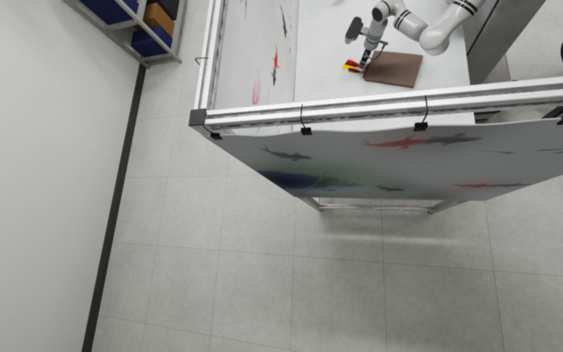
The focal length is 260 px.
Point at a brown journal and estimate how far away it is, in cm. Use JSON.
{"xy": [394, 67], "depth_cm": 116.3}
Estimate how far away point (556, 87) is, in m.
0.348
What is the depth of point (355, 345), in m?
1.618
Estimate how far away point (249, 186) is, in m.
2.082
